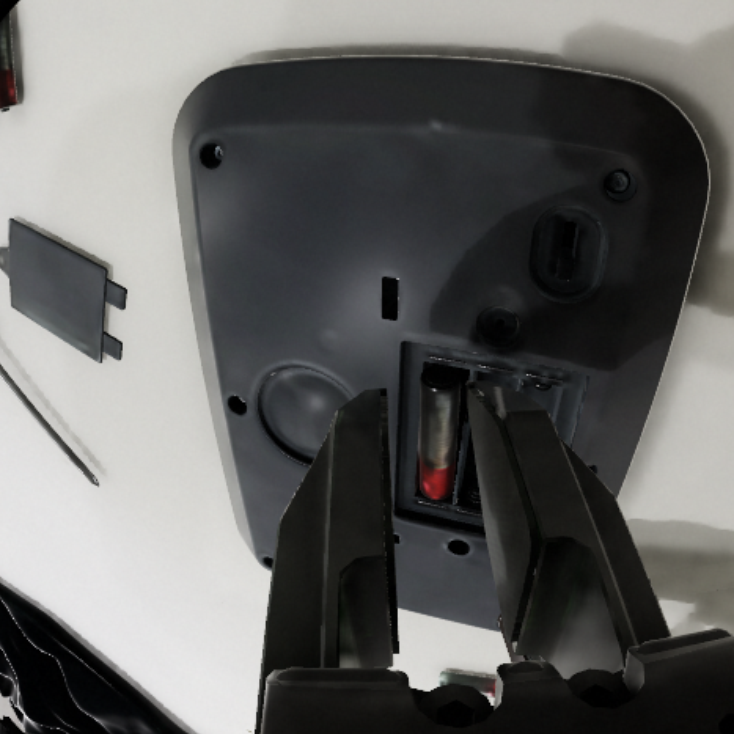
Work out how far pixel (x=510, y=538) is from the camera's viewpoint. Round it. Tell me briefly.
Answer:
7 centimeters.
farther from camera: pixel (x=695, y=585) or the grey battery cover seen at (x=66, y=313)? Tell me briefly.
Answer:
That would be the grey battery cover seen at (x=66, y=313).
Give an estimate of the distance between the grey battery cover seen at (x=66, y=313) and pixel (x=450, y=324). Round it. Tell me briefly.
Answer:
Estimated: 16 centimeters.
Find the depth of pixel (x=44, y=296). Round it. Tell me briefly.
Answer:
It's about 19 centimeters away.
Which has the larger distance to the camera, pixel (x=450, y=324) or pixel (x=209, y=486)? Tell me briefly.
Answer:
The farther one is pixel (x=209, y=486).
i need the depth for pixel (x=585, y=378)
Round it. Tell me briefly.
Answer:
12 centimeters from the camera.
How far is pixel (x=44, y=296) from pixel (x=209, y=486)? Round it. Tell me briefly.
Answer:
The distance is about 11 centimeters.
